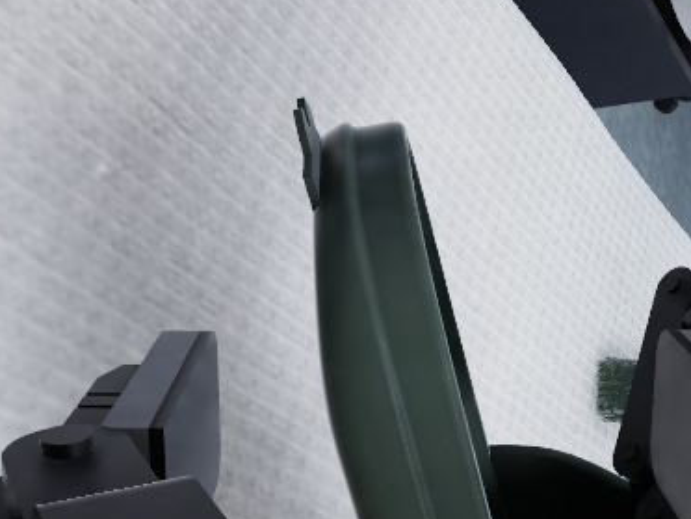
Compare the depth of point (325, 348) and point (210, 13); which is closer to the camera?
point (325, 348)
Compare the depth of point (0, 380) and point (433, 462); which is closer to the camera?
point (433, 462)
Compare the depth of point (25, 252) and point (576, 354); which is closer to the camera?
point (25, 252)
What distance separates point (212, 30) from the camera (centimetres)?
35.2 centimetres
Kindly provide the distance between point (433, 462) and point (25, 252). Measure in centimetres.
12.9 centimetres
